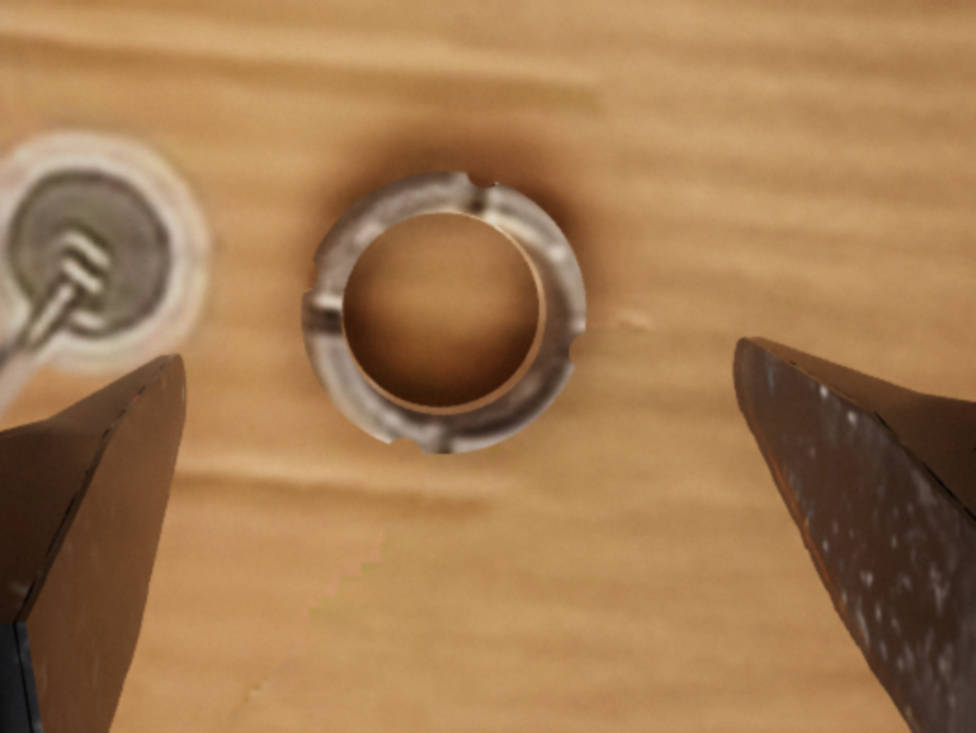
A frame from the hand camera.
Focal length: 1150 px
Euclidean distance, fingertips → the notched metal ring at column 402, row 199 in cm? 3.1 cm.
Straight-line distance, gripper fingertips to the spot at column 432, row 447 in cm? 2.8 cm.
